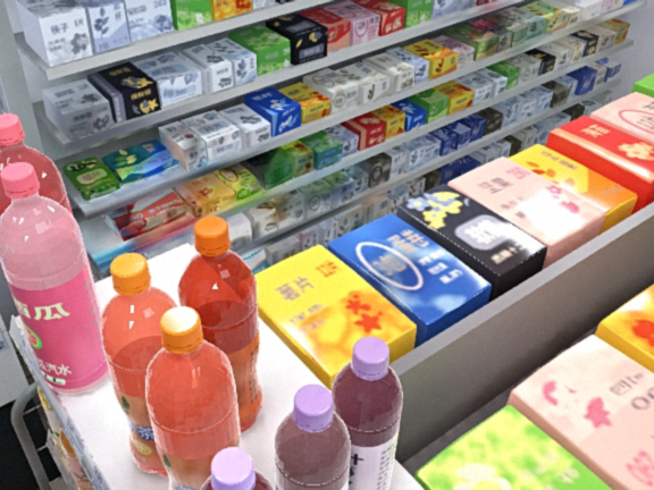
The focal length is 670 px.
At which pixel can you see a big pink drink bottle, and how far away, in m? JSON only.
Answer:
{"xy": [60, 335], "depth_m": 0.691}

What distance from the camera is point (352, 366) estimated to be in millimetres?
569

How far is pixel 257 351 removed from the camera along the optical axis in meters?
0.671

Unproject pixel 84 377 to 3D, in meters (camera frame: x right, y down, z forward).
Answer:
(-0.272, 0.149, 0.742)

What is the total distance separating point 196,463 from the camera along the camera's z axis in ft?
1.812

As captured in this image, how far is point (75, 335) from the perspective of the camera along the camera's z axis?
0.700 m

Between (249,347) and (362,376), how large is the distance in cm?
13.8

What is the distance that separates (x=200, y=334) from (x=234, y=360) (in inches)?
5.96

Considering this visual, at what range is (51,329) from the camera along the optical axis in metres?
0.683

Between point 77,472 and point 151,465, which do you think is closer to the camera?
point 151,465

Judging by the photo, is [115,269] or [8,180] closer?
[115,269]

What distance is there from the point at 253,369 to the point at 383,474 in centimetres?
16.3

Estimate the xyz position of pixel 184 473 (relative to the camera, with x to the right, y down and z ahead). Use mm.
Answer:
(-120, 193, 563)

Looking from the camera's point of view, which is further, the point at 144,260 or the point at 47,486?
the point at 47,486

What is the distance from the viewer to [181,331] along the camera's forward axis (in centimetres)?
48.6

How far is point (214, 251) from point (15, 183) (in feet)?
0.642

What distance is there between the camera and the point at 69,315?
0.682 m

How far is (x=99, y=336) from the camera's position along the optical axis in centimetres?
73.4
